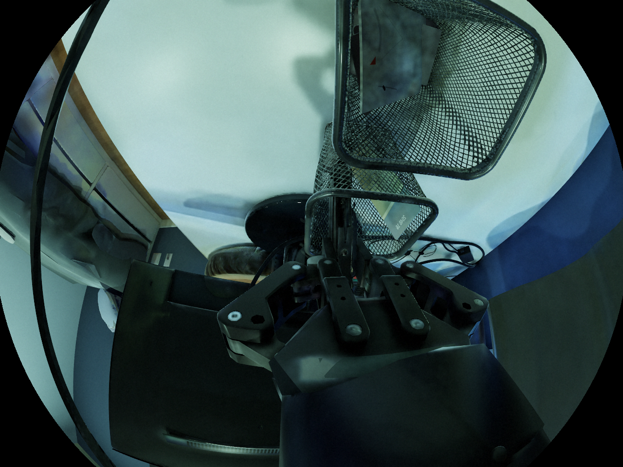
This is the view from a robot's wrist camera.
Prompt: What's the spatial distance between pixel (136, 209) and the gray pen holder at (343, 23) in inches? Answer in a sentence.
Response: The segment joining pixel (136, 209) and the gray pen holder at (343, 23) has a length of 77.1 in.

Prompt: Farther one, the gray pen holder at (343, 23) or pixel (237, 262)? Answer in a sentence.
Response: As for the gray pen holder at (343, 23) and pixel (237, 262), the farther away is pixel (237, 262).

Prompt: How far from the camera would you say pixel (440, 326) is in inches? Tell me briefly.
Response: Pixel (440, 326) has a depth from the camera of 3.0 in.

Prompt: Find the real distance, not the image one, between pixel (441, 380) and pixel (237, 262). In inches, please. Tell me briefly.
Response: Pixel (441, 380) and pixel (237, 262) are 16.6 in apart.

Prompt: is pixel (306, 65) further away than 3 in from cam
Response: yes

Prompt: Length of the straight line joining pixel (306, 65) and pixel (249, 308) in inches? Answer in a sentence.
Response: The direct distance between pixel (306, 65) and pixel (249, 308) works out to 7.3 in.

Prompt: Identify whichever of pixel (441, 380) and pixel (136, 209) lies farther from the camera. Answer in a sentence.
Response: Ranking pixel (441, 380) and pixel (136, 209) by depth, the farther comes out as pixel (136, 209).

